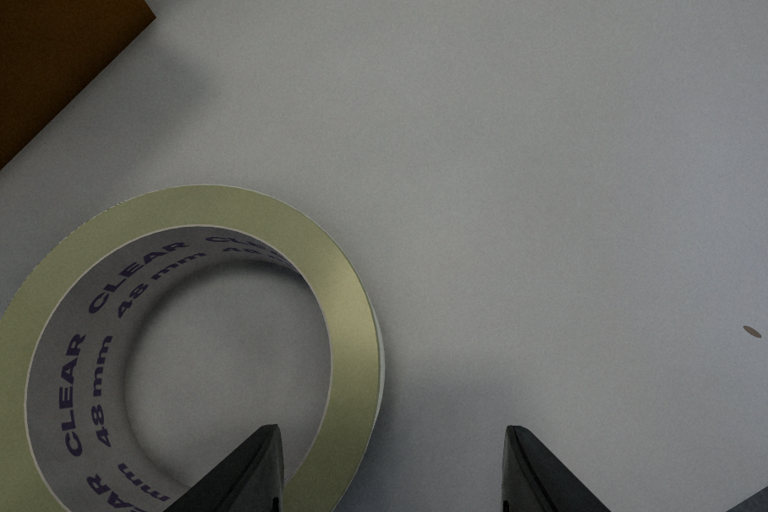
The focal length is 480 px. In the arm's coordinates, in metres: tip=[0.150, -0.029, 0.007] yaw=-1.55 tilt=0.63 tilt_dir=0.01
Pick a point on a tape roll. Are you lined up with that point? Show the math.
Tape roll: pixel (60, 433)
Where the gripper would land if it went straight down: (392, 414)
Error right in the image ≈ -0.088 m
Error up in the image ≈ -0.002 m
Image right, in the arm's axes = (cos(yaw), sin(yaw)) = (cos(-1.55), sin(-1.55)) = (0.021, -1.000)
Image up, in the arm's axes = (-sin(yaw), cos(yaw)) = (1.000, 0.021)
Move = error right * image right + error up * image up = -0.088 * (0.021, -1.000) + (-0.002) * (1.000, 0.021) = (-0.004, 0.088) m
New position = tip + move = (0.150, -0.029) + (-0.004, 0.088) = (0.146, 0.059) m
Distance to move = sqrt((-0.004)^2 + 0.088^2) = 0.088 m
Lined up (within 0.02 m)? 0.088 >= 0.02, so no
